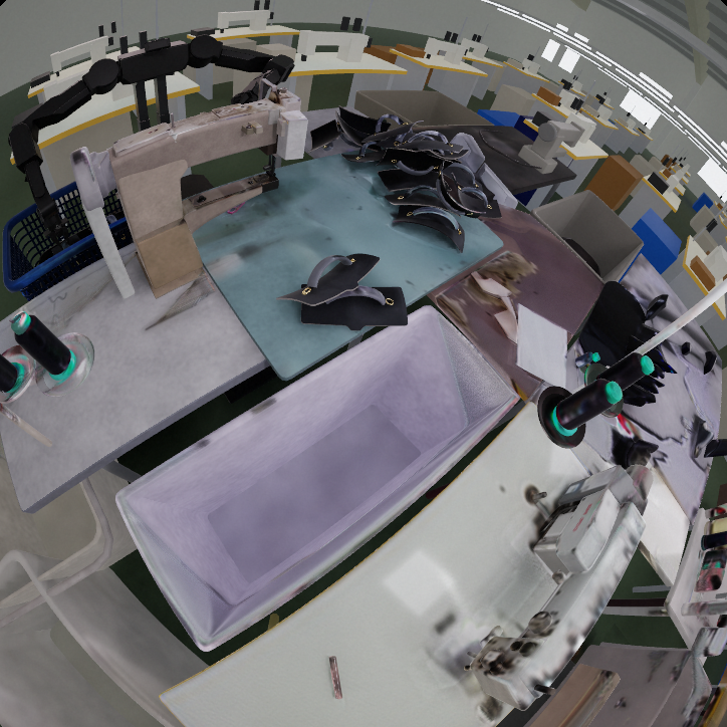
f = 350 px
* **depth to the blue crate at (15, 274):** 0.75 m.
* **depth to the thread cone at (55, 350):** 0.37 m.
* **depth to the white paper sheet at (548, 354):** 0.95 m.
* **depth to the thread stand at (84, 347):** 0.44 m.
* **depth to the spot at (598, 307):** 1.11 m.
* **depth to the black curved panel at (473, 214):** 1.09 m.
